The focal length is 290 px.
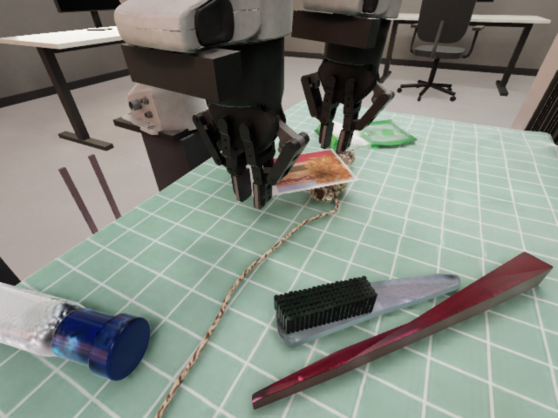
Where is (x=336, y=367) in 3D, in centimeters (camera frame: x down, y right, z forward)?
(12.6, 4.6, 22.6)

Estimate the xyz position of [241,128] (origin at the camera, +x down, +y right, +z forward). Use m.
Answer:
(-0.074, -0.034, 0.264)

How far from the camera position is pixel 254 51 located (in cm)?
21.2

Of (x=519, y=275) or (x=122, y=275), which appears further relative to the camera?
(x=122, y=275)

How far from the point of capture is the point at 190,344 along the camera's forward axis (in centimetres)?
26.1

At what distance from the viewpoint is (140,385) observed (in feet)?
0.77

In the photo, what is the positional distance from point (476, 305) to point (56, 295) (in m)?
0.42

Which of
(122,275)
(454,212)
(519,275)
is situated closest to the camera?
(519,275)

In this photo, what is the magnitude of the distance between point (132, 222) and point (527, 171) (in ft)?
2.14

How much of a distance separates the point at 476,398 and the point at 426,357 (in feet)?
0.13

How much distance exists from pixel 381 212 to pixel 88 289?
0.38 m

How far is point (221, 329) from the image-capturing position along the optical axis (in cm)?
27.2

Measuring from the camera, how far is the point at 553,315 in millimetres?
280

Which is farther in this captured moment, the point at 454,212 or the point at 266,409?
the point at 454,212

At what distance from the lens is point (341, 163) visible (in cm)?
41.1

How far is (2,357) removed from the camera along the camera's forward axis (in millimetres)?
253

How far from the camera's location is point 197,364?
24.7cm
